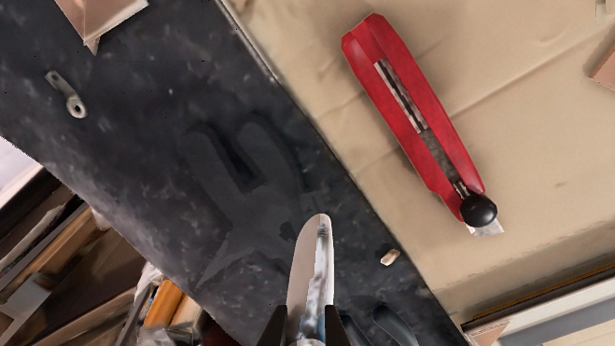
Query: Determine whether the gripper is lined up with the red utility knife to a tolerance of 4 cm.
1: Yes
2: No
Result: 2: No
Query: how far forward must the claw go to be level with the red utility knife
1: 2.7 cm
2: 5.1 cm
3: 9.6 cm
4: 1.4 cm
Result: 3: 9.6 cm
